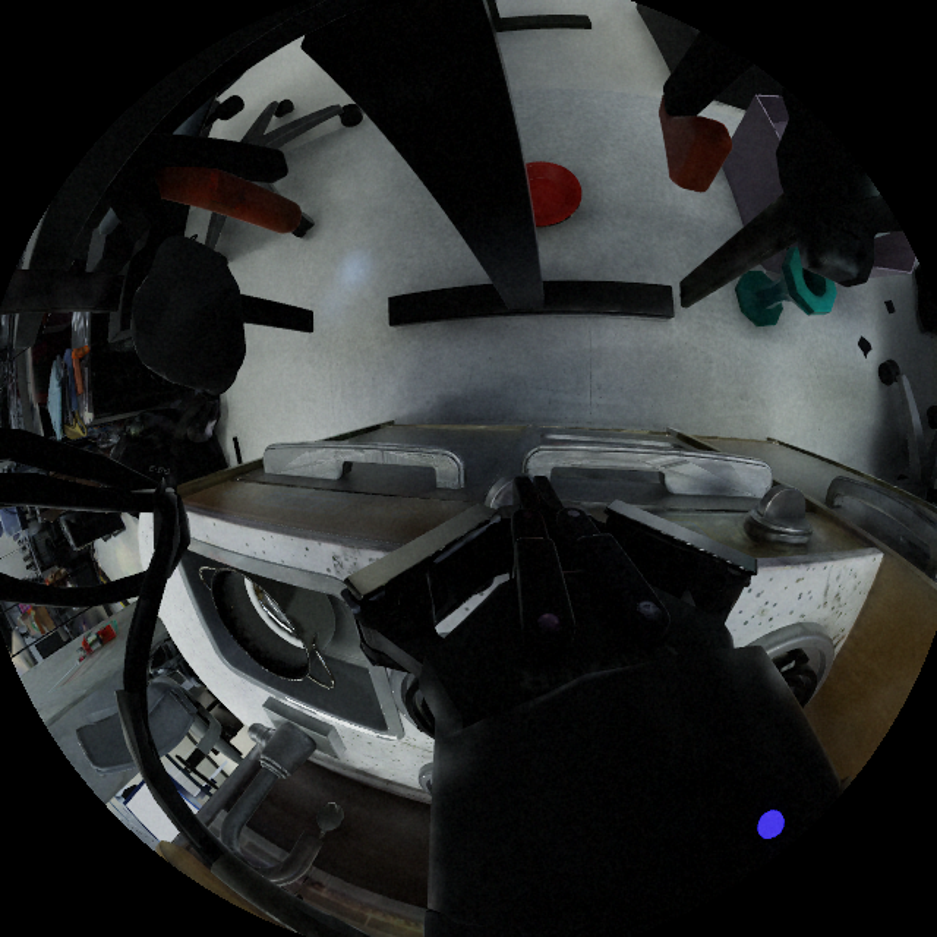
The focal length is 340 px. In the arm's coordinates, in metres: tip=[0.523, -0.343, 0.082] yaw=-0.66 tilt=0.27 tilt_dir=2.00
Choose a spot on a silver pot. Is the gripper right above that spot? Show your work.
Silver pot: pixel (289, 625)
Going straight down, the gripper lands at: (538, 449)
Gap right in the picture: about -0.251 m
Gap up in the picture: about -0.199 m
Picture right, in the arm's axes = (cos(yaw), sin(yaw)) = (cos(-0.66), sin(-0.66)) = (0.790, -0.613)
Picture up, in the arm's axes = (-sin(yaw), cos(yaw)) = (0.613, 0.790)
Move = gap right * picture right + gap up * picture up = -0.251 * (0.790, -0.613) + (-0.199) * (0.613, 0.790) = (-0.320, -0.003) m
Goal = tip + move = (0.523, -0.343) + (-0.320, -0.003) = (0.203, -0.346) m
Length of the move = sqrt((-0.320)^2 + (-0.003)^2) = 0.320 m
Lined up (within 0.02 m)? 0.320 >= 0.02, so no
